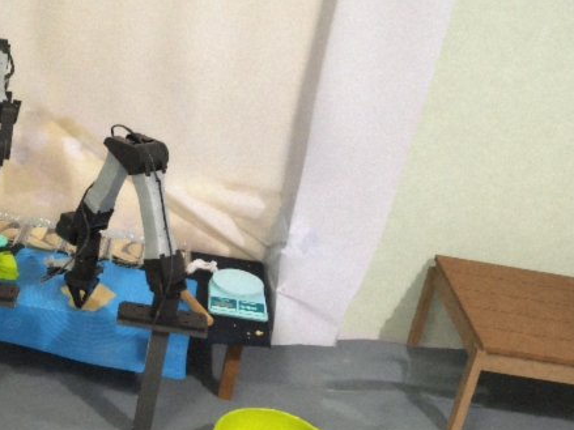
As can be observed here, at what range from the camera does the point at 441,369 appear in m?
2.940

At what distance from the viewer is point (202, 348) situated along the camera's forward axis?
9.305ft

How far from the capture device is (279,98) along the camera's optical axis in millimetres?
2699

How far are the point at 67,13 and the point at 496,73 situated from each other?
1.250m

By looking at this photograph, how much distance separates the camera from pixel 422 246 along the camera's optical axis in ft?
10.116

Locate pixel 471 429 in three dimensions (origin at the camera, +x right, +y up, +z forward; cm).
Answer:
(50.8, -59.4, 275.4)

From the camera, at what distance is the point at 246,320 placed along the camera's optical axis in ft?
8.371

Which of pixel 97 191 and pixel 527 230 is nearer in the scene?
pixel 97 191

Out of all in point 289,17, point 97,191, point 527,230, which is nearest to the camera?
point 97,191

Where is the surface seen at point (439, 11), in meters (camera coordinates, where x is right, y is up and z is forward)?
(0.374, 0.501, 2.399)

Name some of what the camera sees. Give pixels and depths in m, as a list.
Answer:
- mint digital kitchen scale [229,296]: 2.609 m
- lime green bowl [260,425]: 2.400 m

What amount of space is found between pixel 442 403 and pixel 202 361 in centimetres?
70.1

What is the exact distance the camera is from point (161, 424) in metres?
2.427

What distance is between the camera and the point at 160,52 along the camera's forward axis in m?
2.618

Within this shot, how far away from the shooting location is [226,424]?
2338mm

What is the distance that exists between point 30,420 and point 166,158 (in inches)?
28.45

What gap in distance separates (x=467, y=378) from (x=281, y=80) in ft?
3.093
